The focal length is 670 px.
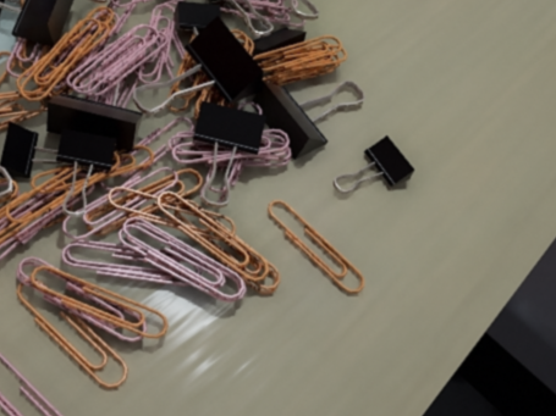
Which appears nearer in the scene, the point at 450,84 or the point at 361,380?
the point at 361,380

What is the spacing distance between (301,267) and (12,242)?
10.2cm

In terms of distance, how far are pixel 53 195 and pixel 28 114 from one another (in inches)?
1.61

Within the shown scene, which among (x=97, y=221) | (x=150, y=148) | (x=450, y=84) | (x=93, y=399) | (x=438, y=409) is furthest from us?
(x=438, y=409)

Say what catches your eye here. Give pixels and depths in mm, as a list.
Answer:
- orange paper clip [297,239]: 250 mm

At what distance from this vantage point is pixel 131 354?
21.4 centimetres

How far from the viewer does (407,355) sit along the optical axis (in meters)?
0.239

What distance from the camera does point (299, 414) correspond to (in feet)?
0.717

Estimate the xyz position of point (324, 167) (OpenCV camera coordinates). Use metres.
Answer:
(0.019, -0.017, 0.273)

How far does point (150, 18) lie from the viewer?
28.3cm

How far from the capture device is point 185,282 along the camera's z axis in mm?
232

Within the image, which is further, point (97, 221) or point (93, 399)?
point (97, 221)

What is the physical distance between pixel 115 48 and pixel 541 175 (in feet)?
0.632

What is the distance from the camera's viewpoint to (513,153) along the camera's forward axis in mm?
304

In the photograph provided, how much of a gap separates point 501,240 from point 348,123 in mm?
80

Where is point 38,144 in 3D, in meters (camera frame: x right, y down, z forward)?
(-0.089, -0.024, 0.245)

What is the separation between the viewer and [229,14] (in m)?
0.304

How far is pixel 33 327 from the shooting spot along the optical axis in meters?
0.211
